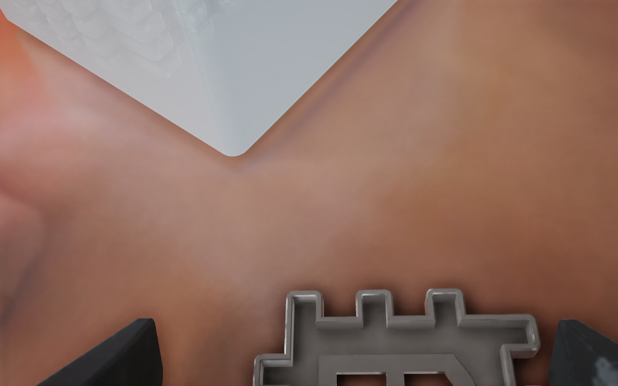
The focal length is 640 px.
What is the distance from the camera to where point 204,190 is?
0.502 ft

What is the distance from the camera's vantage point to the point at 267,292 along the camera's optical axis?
0.450ft

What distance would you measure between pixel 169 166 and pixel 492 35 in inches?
3.69

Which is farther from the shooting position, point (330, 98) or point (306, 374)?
point (330, 98)

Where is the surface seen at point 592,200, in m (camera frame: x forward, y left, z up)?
(0.144, -0.064, -0.002)

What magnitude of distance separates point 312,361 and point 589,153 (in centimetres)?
8.2

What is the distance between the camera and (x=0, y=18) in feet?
0.636

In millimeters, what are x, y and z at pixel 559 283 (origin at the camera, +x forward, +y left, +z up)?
(133, -52, -19)

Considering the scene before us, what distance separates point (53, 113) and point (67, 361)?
0.071m

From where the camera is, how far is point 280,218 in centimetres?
14.7

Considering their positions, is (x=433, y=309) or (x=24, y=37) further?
(x=24, y=37)

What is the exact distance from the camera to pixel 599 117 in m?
0.157

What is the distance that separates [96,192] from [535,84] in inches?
4.47

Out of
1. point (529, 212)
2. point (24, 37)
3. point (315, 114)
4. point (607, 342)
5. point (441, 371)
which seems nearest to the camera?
point (607, 342)

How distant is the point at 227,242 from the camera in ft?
0.474

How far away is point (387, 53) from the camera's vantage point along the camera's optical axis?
0.571 feet

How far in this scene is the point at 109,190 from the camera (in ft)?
0.508

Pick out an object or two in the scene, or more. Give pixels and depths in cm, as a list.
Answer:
- grey grid block (477, 353): 12.4 cm
